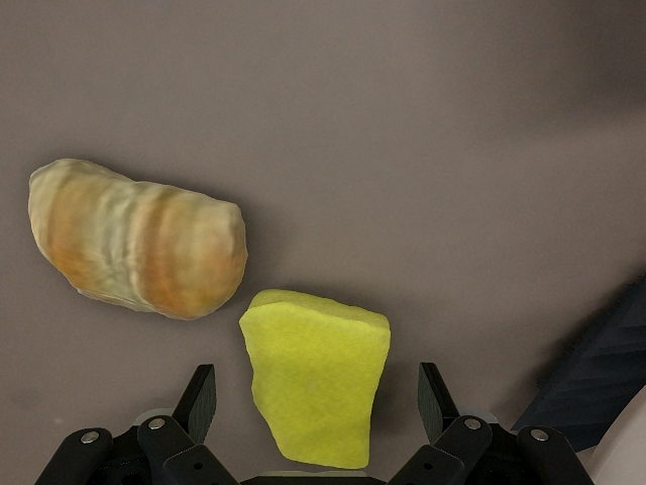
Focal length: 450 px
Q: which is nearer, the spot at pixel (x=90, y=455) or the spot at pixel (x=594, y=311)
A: spot at pixel (x=90, y=455)
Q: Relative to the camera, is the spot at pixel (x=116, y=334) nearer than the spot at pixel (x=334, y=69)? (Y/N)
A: N
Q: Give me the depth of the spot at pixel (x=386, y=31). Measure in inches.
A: 6.9
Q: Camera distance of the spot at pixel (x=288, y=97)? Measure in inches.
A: 7.2
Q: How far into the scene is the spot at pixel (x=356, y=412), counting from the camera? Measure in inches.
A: 7.3
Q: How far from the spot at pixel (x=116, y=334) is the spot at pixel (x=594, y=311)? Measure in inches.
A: 8.7
